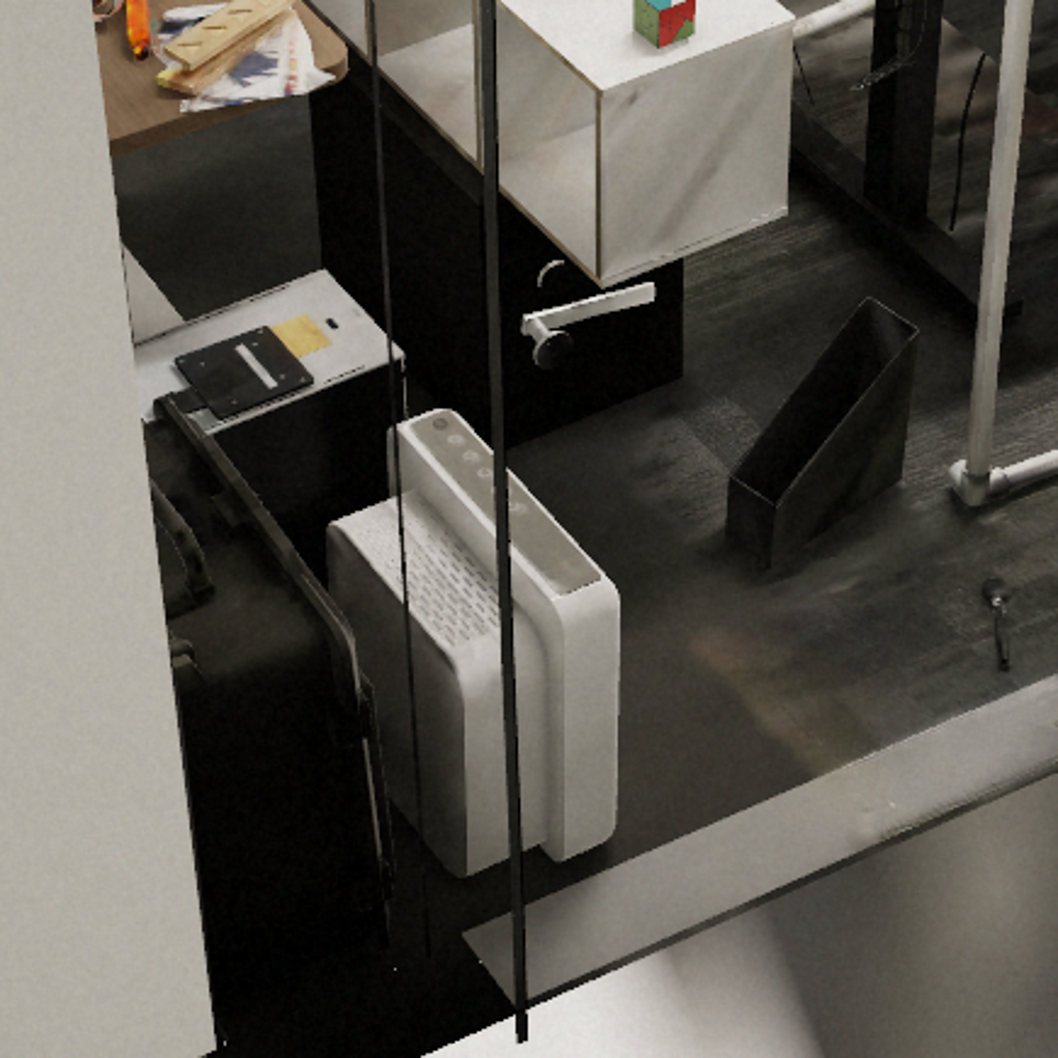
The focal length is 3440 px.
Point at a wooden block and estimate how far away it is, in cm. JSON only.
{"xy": [229, 25], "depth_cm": 446.4}
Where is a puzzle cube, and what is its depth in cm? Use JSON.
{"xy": [674, 8], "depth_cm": 431.8}
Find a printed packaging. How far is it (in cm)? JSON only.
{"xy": [283, 71], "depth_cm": 445.5}
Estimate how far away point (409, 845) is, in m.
4.394
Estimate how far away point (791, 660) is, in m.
4.624
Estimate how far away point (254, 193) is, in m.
5.468
